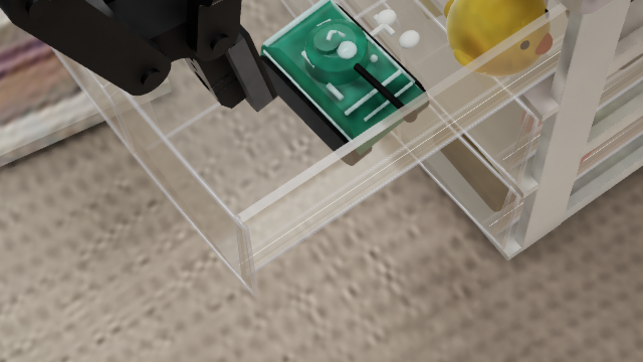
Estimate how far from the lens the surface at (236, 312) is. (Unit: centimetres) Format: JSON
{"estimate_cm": 56.4}
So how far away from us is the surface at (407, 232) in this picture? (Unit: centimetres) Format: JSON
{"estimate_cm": 57.8}
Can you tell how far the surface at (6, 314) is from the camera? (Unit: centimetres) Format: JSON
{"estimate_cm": 56.6}
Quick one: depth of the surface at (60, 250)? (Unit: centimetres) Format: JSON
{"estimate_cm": 57.8}
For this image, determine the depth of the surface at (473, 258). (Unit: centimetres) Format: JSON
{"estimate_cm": 57.2}
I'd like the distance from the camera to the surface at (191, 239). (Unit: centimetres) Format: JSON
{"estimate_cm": 57.9}
